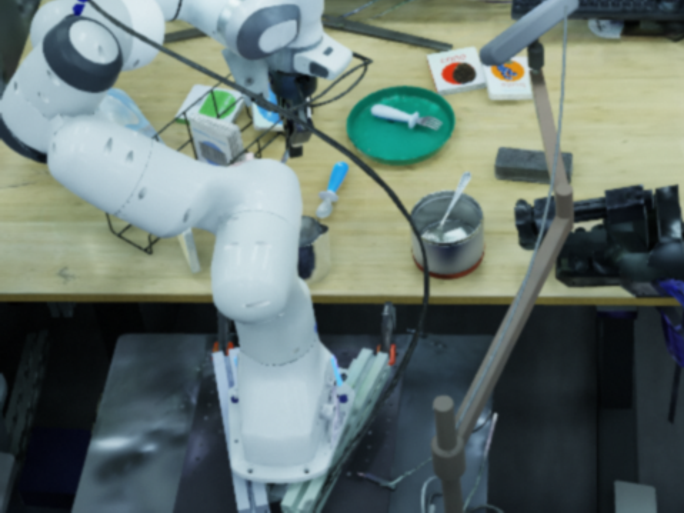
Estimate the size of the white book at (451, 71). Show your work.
Real span ~ 8.9 cm
Endpoints: (431, 76), (481, 66)
Span in pixels = sqrt((481 - 431)**2 + (76 - 66)**2) = 51 px
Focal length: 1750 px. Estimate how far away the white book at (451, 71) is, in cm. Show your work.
Depth = focal length * real span / span in pixels = 1750 * 8.9 / 51 = 305.4 cm
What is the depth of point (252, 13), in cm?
251.4
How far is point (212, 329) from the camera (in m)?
3.68
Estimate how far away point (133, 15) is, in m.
2.34
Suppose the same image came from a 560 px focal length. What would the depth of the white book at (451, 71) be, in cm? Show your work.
Depth = focal length * real span / span in pixels = 560 * 8.9 / 51 = 97.7 cm
